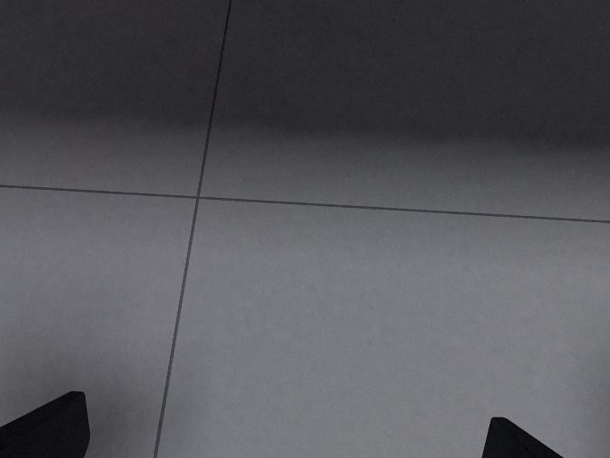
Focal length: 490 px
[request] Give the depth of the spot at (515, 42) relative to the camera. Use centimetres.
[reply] Close to 73.0 centimetres.
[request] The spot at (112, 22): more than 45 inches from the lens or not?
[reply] no
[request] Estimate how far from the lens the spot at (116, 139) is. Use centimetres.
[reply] The spot at (116, 139) sits about 62.9 centimetres away.
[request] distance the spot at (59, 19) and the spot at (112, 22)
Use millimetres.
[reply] Somewhere around 78 millimetres.
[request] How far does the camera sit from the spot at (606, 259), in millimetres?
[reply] Close to 582 millimetres.
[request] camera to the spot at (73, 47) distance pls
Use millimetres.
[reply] Roughly 694 millimetres.
